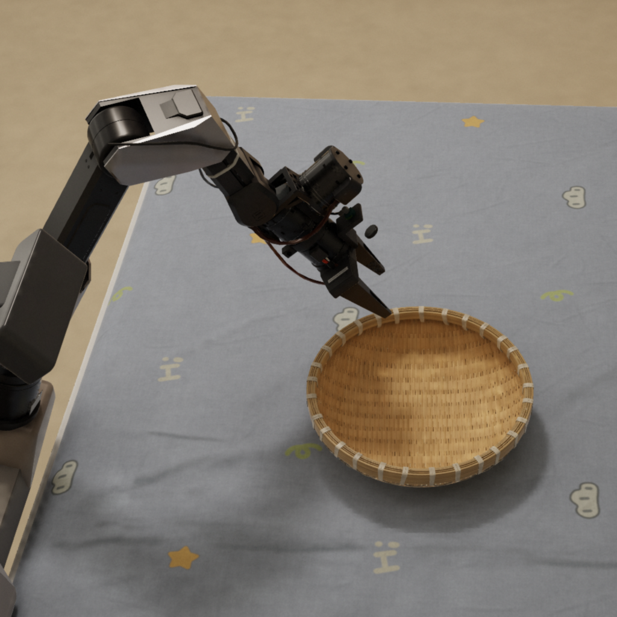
Question: Which of these is closer to the viewer: the surface at 412,1 or the surface at 2,385?
a. the surface at 2,385
b. the surface at 412,1
Answer: a. the surface at 2,385

Question: Which of these is closer to the viewer: the surface at 198,23 or the tan woven basket at 378,399?
a. the tan woven basket at 378,399
b. the surface at 198,23
Answer: a. the tan woven basket at 378,399

Question: Which of these is closer to the viewer: the surface at 218,375 or the surface at 35,335?
a. the surface at 218,375
b. the surface at 35,335
Answer: b. the surface at 35,335

Question: Estimate the distance that separates the tan woven basket at 378,399 and the surface at 538,573.
a. 0.3 m
b. 0.7 m
Answer: a. 0.3 m

Question: What's the camera depth reading for the surface at 119,478?
a. 7.2 m
b. 1.8 m
c. 3.6 m
d. 0.9 m
Answer: b. 1.8 m

Question: Work out how far the surface at 218,375 is from the surface at 2,385.
a. 0.9 m
b. 1.5 m
c. 0.3 m
d. 0.5 m
Answer: c. 0.3 m

